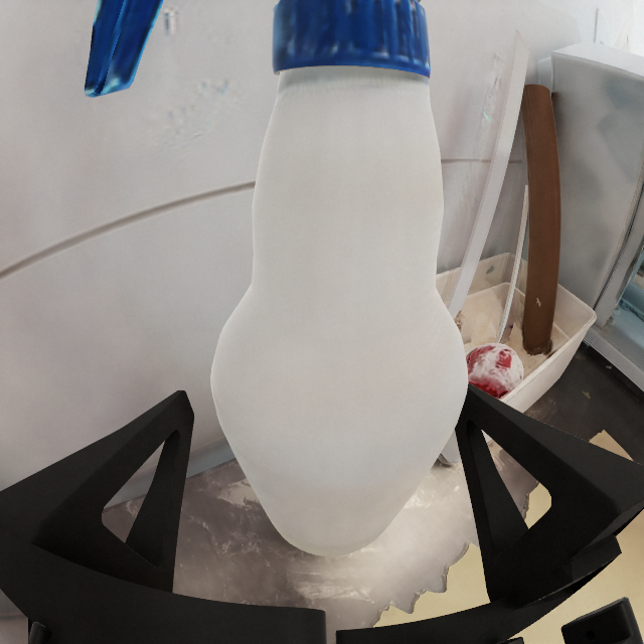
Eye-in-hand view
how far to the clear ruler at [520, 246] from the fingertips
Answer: 23.2 centimeters
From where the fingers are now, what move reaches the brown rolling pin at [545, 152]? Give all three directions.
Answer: 18.8 centimeters right, then 10.3 centimeters up, then 15.1 centimeters forward
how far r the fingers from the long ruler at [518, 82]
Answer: 24.6 centimeters
